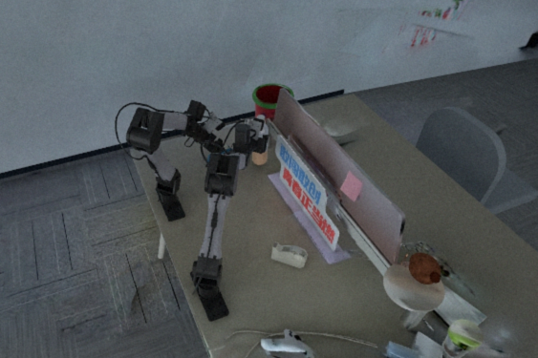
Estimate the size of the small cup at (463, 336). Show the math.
Real span ≈ 13.4 cm
Endpoints: (444, 356), (476, 324)
Apparent span = √((476 − 444)² + (356 − 324)²) = 45 px
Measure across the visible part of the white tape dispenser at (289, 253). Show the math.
Real span ≈ 11.8 cm
Endpoints: (272, 248), (305, 259)
Apparent span = √((305 − 272)² + (259 − 248)²) = 35 px
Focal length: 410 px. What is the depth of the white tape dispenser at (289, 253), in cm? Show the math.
Depth = focal length × real span ÷ apparent span = 410 × 11.8 ÷ 35 = 138.2 cm
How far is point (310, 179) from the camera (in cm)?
144.2
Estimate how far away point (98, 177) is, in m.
2.88
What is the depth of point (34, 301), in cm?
220.3
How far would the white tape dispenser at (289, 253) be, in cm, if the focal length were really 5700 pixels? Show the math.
Depth = focal length × real span ÷ apparent span = 5700 × 11.8 ÷ 35 = 1921.7 cm
